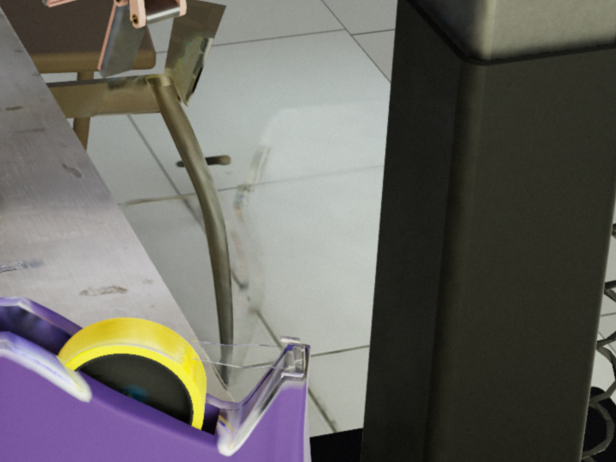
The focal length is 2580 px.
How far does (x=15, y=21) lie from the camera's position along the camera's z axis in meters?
2.879

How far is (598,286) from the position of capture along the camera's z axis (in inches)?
77.84

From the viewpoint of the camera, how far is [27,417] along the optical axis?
4.733 ft

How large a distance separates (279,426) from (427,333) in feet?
1.772

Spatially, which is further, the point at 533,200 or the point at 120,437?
the point at 533,200

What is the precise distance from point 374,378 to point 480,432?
0.398 feet

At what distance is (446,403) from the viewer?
198.2 cm

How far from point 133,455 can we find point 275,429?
81 millimetres

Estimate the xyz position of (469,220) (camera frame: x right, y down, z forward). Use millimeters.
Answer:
(118, -8, 1898)

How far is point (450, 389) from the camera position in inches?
77.79

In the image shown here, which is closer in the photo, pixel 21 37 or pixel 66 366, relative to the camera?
pixel 66 366

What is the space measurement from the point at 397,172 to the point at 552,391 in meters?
0.211

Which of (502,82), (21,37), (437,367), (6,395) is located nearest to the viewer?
(6,395)

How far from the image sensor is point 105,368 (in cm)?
145.6

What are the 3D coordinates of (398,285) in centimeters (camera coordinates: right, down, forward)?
(7.1, 4.2, 201.3)

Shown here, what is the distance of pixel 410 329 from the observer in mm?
2002

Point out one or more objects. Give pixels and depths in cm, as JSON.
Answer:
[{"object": "purple tape dispenser", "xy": [132, 452], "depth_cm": 144.8}]

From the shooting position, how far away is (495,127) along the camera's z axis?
1863 millimetres
